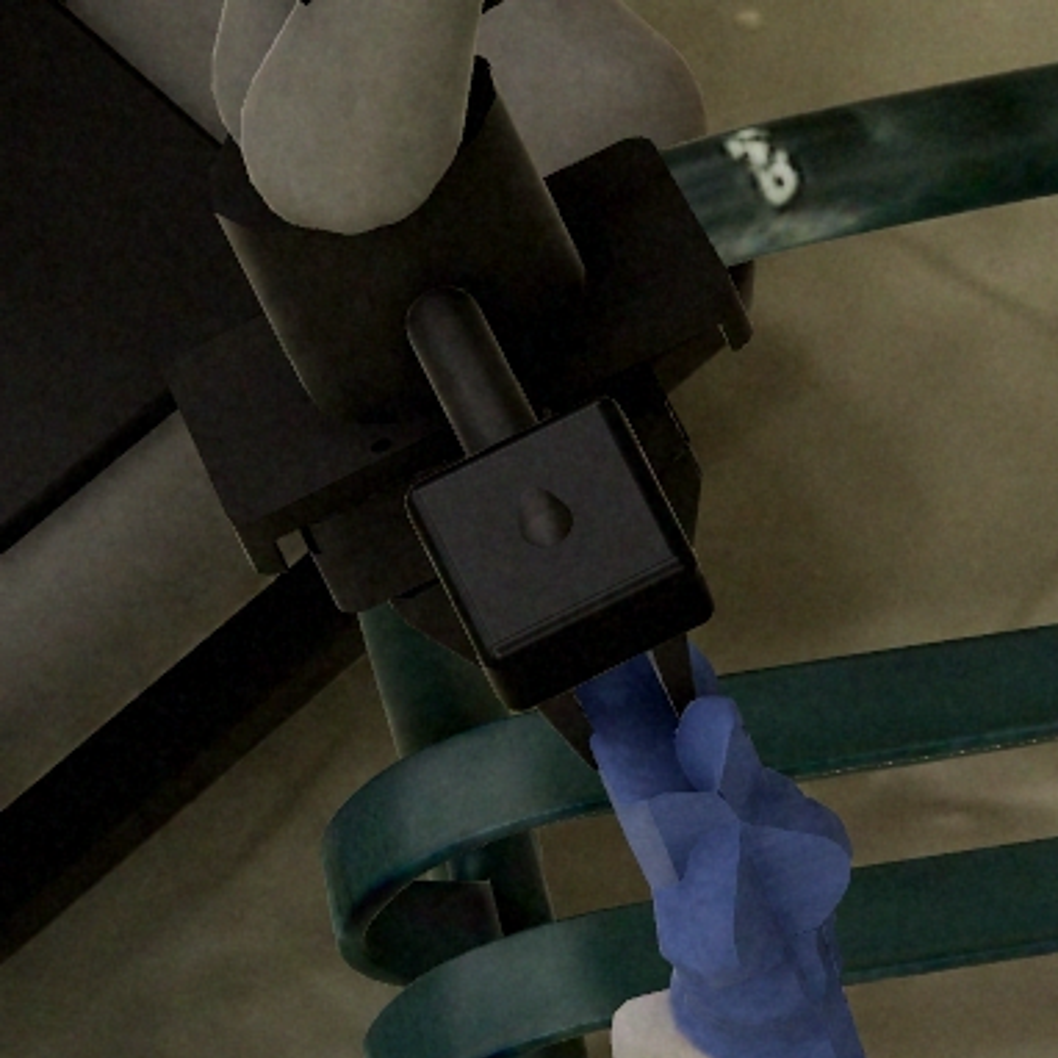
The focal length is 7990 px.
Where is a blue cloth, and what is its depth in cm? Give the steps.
Pixel: (779, 973)
Edge pixels: (612, 1050), (841, 983)
Span in the image = √((841 − 612)² + (1050 − 983)²) = 239 px
Real span ≈ 4.7 cm
Distance from the camera = focal length × real span ÷ span in the image = 7990 × 4.7 ÷ 239 = 157.1 cm
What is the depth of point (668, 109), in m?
2.43
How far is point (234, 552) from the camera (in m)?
2.37
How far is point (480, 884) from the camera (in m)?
2.17
